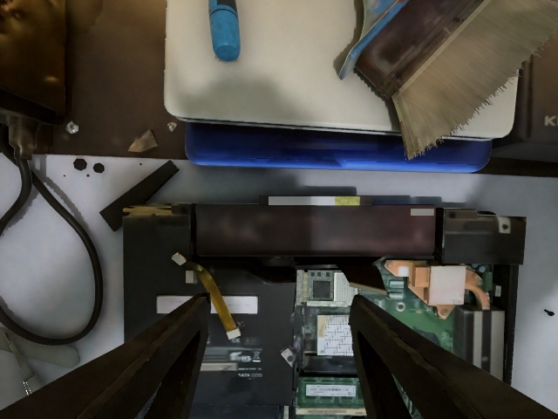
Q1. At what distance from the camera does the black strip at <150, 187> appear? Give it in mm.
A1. 201

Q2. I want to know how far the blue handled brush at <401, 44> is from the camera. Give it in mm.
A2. 128

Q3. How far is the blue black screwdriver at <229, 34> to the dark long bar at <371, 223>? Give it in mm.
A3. 164

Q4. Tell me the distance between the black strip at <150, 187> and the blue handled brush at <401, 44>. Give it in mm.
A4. 218

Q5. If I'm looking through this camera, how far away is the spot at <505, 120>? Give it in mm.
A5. 150

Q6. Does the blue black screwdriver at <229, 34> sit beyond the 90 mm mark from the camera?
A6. yes

